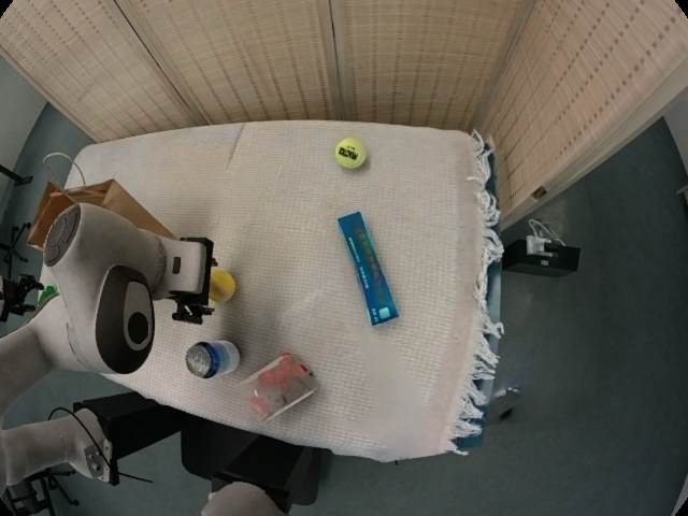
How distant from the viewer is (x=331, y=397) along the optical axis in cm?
50.6

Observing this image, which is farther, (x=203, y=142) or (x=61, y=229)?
(x=203, y=142)

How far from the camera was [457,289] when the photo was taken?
53.9 cm

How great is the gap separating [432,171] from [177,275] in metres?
0.539

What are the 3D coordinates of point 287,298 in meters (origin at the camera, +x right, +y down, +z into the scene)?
(-0.111, 0.079, 0.555)

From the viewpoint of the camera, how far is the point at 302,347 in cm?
53.0

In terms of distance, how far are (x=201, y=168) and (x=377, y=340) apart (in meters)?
0.584

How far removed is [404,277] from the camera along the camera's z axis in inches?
21.72

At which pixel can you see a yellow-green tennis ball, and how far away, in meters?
[352, 154], 0.559 meters

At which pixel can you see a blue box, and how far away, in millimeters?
[369, 271], 506 millimeters

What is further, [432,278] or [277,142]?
[277,142]

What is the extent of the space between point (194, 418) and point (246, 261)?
0.954m

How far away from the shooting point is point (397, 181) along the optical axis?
60.3 cm

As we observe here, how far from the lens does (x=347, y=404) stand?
50.0cm

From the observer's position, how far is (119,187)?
350mm

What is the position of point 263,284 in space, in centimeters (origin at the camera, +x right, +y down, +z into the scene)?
(-16.1, 5.3, 56.5)

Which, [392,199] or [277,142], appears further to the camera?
[277,142]

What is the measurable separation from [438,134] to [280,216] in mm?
418

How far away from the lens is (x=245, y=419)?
49.9 cm

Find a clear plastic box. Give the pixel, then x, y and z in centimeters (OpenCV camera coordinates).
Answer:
(299, 382), at (-7.3, 20.3, 43.9)
